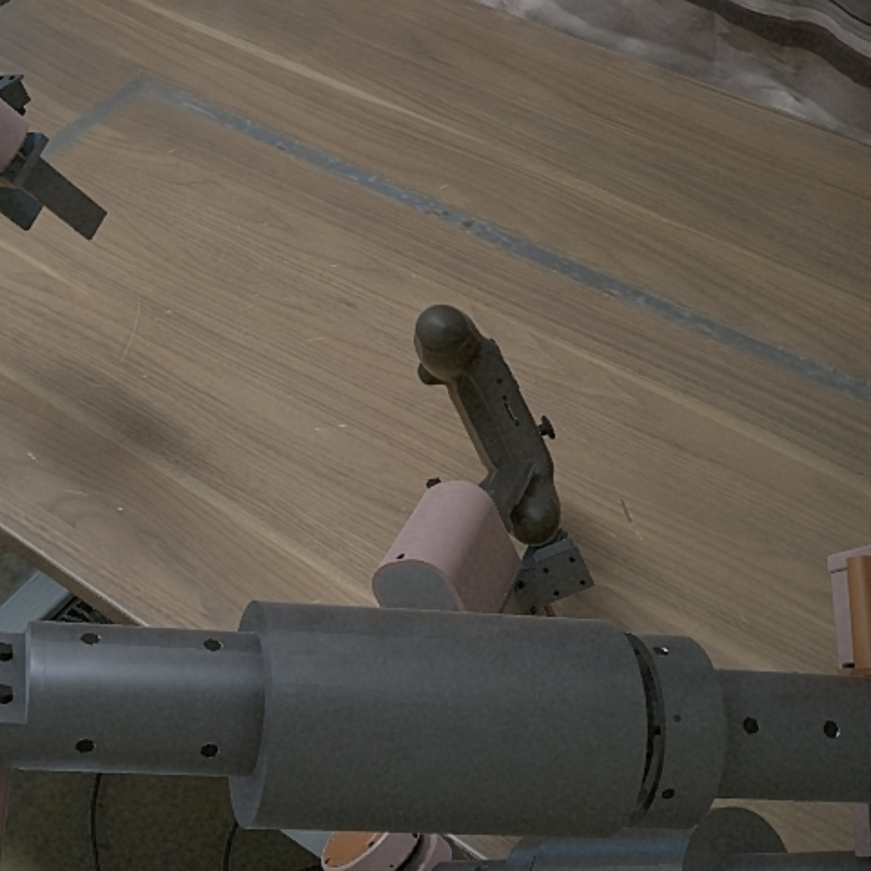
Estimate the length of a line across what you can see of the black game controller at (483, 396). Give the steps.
Real size ≈ 15.7 cm
Endpoints: (433, 305), (557, 532)
Size in the image = √((557 − 433)² + (532 − 305)²) = 259 px
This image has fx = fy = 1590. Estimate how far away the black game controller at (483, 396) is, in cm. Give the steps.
Distance = focal length × real size / size in the image = 1590 × 15.7 / 259 = 96.4 cm
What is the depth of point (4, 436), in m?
1.226
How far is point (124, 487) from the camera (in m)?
1.179
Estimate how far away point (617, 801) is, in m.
0.461
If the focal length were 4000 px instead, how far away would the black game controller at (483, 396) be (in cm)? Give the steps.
Distance = focal length × real size / size in the image = 4000 × 15.7 / 259 = 242.5 cm
